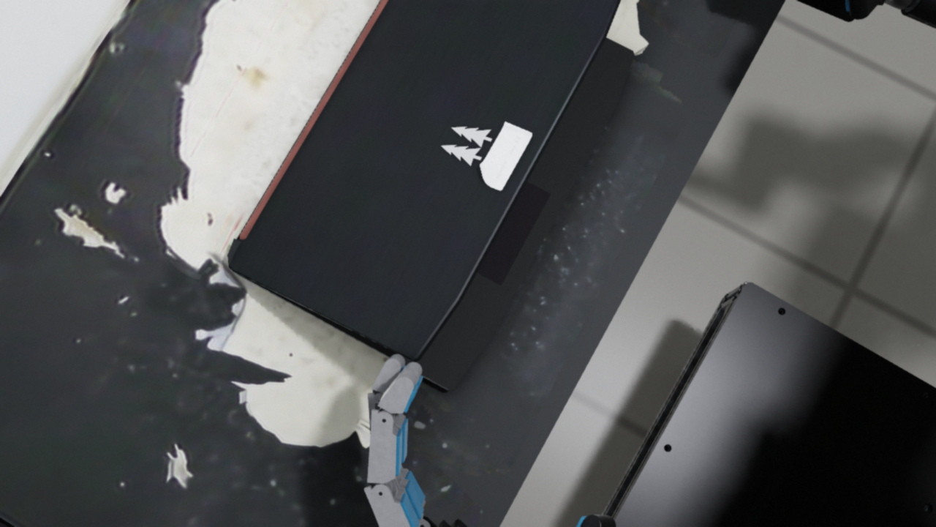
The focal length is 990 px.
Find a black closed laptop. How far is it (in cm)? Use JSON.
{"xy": [431, 188], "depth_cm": 89.1}
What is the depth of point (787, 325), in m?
1.352
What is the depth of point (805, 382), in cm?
133.7
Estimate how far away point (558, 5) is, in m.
0.913
